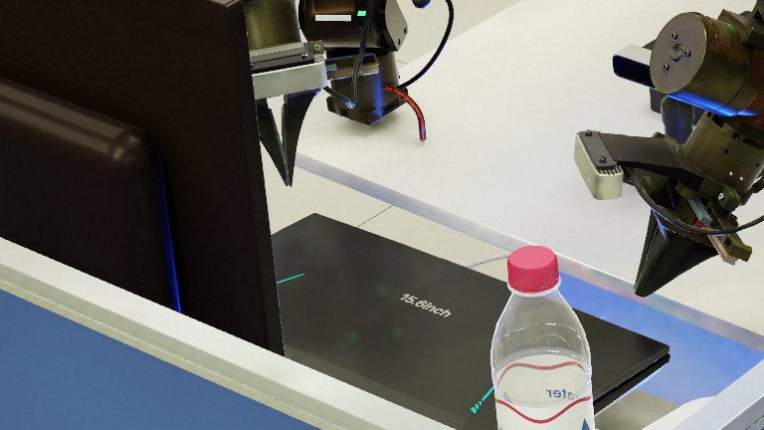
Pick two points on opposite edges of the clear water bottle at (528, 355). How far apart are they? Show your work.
Physical size ~ 6.4 cm
Opposite edges: (490, 357), (589, 352)
Size in pixels = sqrt((589 - 490)**2 + (357 - 352)**2) = 99 px
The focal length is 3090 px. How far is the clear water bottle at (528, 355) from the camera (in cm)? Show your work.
Distance from the camera = focal length * physical size / size in pixels = 3090 * 6.4 / 99 = 199.8 cm
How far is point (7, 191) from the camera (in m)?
1.898
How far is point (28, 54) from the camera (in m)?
1.885
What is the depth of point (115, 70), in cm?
183.0
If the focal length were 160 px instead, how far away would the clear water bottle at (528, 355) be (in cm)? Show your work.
Distance from the camera = focal length * physical size / size in pixels = 160 * 6.4 / 99 = 10.3 cm
